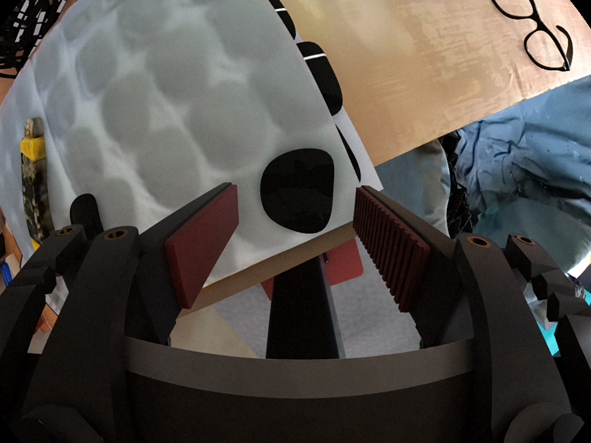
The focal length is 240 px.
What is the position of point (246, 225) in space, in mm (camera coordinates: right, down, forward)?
(-33, 3, 160)

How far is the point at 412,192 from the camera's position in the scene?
0.261 m

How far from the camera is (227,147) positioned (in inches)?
5.61

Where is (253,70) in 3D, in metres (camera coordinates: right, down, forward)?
(-0.026, -0.091, 0.126)

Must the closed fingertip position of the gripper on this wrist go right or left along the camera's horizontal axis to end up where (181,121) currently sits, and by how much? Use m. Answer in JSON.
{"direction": "left", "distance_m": 0.073}

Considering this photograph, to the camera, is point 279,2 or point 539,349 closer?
point 539,349

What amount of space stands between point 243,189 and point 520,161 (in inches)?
33.99

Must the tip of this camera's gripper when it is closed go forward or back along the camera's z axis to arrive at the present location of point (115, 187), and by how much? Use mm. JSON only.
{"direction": "forward", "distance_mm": 24}

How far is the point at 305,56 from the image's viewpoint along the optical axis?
0.413ft

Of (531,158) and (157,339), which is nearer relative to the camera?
(157,339)

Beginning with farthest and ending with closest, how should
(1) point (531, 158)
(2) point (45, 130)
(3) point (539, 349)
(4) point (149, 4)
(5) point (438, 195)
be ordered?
(1) point (531, 158) > (5) point (438, 195) > (2) point (45, 130) > (4) point (149, 4) > (3) point (539, 349)

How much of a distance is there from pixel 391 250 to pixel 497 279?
0.044m

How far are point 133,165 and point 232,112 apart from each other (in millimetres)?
82

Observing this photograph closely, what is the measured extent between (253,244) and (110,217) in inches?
4.79

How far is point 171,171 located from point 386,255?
0.140m

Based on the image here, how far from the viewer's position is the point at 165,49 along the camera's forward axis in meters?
0.116

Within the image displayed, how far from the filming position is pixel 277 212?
0.154m

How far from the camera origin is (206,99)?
0.432 feet

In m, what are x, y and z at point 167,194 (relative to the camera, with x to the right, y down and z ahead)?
(-0.089, -0.019, 0.152)

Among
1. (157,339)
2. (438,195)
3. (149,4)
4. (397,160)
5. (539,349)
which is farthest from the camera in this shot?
(397,160)

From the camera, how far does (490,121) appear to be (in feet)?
1.612

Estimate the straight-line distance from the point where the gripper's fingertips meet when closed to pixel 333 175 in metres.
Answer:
0.037

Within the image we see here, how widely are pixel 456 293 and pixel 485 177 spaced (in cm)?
74.0

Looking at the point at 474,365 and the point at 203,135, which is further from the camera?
the point at 203,135

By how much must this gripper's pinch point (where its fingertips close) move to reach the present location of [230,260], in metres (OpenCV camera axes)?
(-0.047, 0.037, 0.046)

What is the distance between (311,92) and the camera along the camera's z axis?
0.132m

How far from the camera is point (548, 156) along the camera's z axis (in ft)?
1.415
